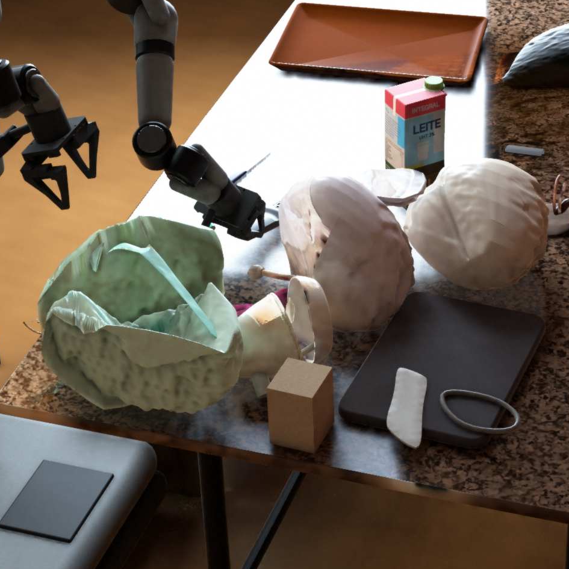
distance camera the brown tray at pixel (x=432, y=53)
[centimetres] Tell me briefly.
365cm from the camera.
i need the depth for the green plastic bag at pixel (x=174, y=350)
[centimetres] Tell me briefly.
Maybe 260cm.
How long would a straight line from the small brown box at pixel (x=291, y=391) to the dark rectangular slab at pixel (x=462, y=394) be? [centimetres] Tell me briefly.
Roughly 27cm.
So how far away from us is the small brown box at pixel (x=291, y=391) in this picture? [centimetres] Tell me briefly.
Close to 261cm.
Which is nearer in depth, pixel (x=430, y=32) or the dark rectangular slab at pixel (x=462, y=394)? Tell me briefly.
The dark rectangular slab at pixel (x=462, y=394), I think.
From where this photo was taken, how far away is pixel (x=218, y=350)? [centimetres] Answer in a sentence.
The depth is 259cm.
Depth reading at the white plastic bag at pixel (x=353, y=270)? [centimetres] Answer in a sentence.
It's 283cm away.
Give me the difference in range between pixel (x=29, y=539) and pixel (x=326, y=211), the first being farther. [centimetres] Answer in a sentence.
My estimate is 53cm.
